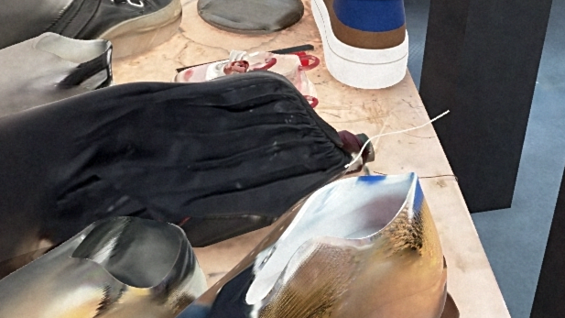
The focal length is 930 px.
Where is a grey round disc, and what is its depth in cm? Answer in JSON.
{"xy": [259, 10], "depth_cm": 119.1}
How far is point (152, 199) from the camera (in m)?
0.786
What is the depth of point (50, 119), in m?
0.836
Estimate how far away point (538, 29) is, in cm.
146.1
